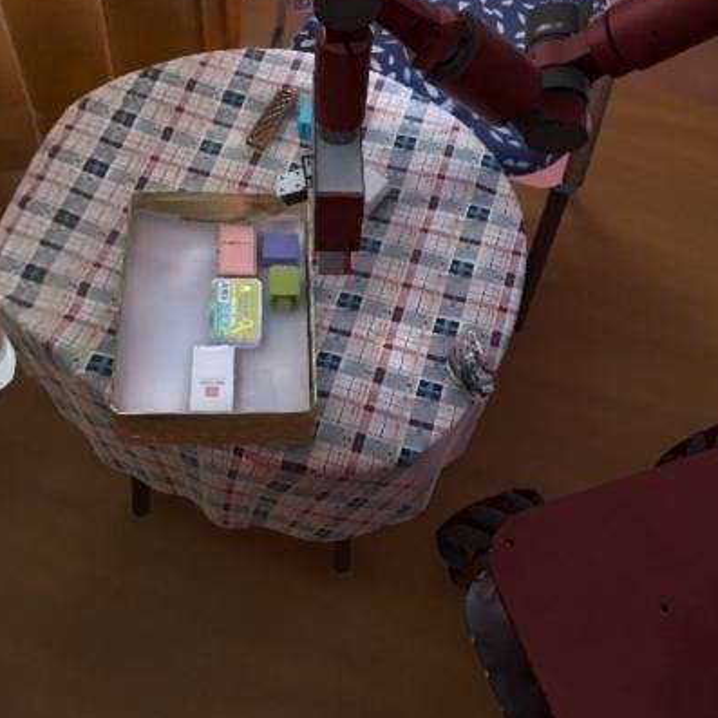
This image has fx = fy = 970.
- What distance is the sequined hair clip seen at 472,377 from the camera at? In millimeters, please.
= 1018
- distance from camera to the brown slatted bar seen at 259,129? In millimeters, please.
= 1214
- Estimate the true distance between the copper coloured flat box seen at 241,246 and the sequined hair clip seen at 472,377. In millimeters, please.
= 298
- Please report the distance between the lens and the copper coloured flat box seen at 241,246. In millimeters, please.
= 1092
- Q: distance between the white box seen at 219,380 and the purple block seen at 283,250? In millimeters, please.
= 186
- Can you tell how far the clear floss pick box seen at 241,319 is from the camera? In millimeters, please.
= 1025
